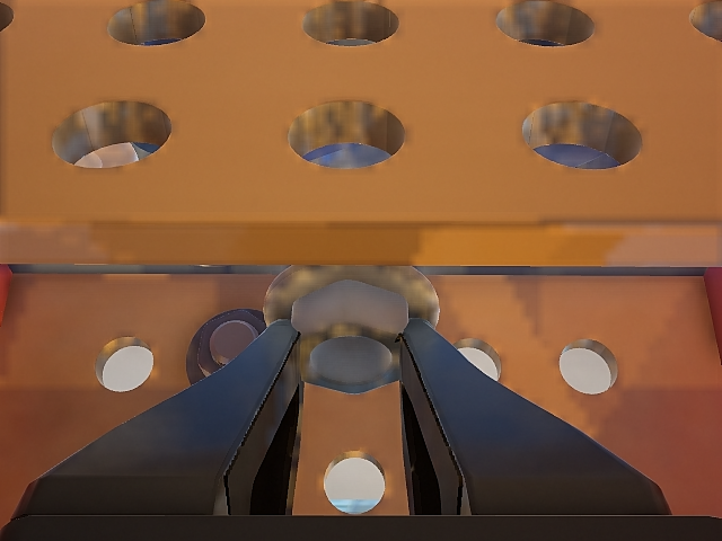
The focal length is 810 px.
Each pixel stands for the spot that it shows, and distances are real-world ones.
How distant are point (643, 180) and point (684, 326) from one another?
0.496 feet

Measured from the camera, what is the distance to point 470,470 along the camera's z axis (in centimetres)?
8.0

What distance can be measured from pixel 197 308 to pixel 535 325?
0.342 feet

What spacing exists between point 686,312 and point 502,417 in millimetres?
175

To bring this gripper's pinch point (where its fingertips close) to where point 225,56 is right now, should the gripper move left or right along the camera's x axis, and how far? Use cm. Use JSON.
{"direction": "left", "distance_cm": 2.1}

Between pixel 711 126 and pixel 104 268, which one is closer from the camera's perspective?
pixel 711 126

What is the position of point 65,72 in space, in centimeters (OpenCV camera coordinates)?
(-4.8, -3.2, 13.2)

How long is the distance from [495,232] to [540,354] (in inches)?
5.71

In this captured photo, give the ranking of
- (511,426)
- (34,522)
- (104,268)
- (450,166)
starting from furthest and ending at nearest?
(104,268), (450,166), (511,426), (34,522)

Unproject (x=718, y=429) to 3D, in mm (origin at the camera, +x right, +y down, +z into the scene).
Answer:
(103, 46, 232)

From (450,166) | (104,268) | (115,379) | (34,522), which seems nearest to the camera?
(34,522)

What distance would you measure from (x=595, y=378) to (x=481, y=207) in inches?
9.96

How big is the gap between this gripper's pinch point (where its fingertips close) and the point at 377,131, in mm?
44

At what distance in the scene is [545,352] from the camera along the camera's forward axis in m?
0.243

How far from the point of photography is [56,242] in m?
0.108

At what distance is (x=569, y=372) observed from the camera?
0.336m

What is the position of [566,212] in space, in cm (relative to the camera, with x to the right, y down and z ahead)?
(2.7, -0.8, 10.6)

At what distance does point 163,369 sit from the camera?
0.241 meters

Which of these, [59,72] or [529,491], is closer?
[529,491]

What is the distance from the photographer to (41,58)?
13.5 cm

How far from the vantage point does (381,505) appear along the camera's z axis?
223 mm

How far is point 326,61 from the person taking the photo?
0.134 m

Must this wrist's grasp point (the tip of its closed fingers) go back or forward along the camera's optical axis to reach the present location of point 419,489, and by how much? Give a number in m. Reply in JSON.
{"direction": "back", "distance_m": 0.020}

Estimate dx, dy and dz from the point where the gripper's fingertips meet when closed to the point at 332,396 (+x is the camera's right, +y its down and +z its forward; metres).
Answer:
(-0.007, 0.023, 0.085)

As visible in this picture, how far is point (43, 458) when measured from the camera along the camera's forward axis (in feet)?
0.753

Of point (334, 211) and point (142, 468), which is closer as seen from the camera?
point (142, 468)

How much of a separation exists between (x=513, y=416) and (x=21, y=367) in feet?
0.621
